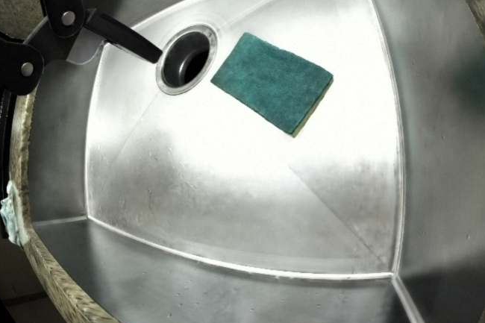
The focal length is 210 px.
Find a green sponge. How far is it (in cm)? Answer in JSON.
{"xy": [286, 103], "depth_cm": 19.4}
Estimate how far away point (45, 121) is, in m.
0.236
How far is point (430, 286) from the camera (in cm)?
8.8
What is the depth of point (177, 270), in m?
0.191
